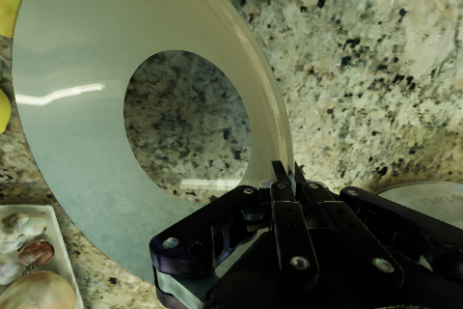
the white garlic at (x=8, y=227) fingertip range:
35 cm.
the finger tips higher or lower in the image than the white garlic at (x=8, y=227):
Higher.
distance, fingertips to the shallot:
37 cm.
